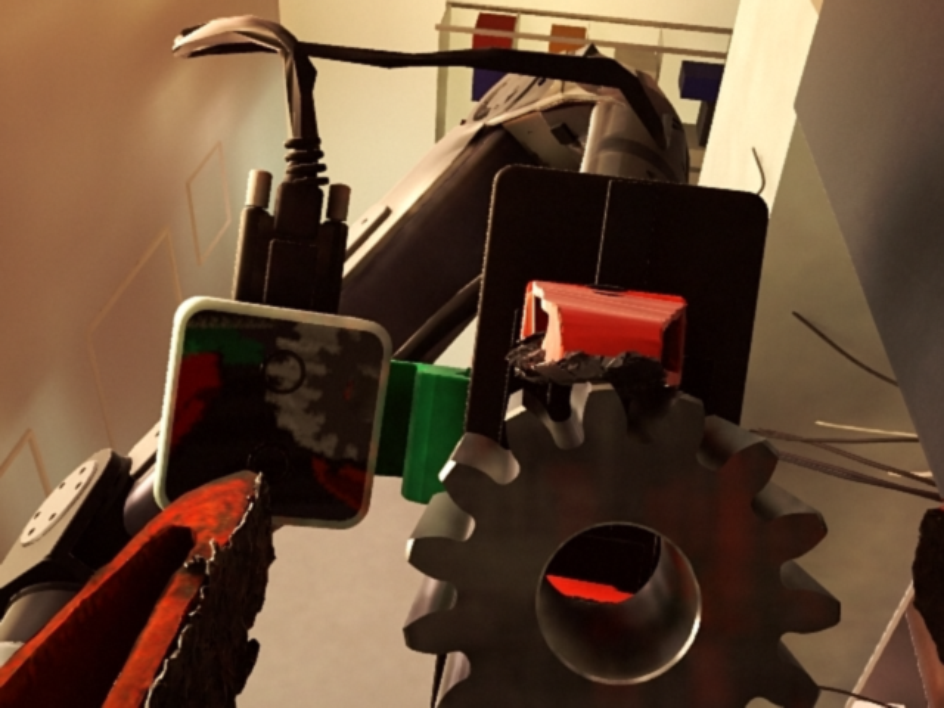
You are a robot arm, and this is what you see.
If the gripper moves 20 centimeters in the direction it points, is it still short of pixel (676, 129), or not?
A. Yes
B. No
A

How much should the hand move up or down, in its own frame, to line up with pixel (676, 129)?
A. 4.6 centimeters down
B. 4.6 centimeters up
A

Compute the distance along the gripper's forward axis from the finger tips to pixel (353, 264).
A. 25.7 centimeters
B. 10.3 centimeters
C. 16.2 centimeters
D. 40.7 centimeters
D

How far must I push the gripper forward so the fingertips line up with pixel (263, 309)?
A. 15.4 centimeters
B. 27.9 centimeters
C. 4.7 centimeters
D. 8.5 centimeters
D

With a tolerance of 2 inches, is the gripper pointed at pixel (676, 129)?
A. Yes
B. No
B

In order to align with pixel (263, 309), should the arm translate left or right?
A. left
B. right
A

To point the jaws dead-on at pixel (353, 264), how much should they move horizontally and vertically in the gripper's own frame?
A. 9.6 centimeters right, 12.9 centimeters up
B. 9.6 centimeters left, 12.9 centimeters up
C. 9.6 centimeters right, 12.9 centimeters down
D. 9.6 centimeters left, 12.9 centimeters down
D

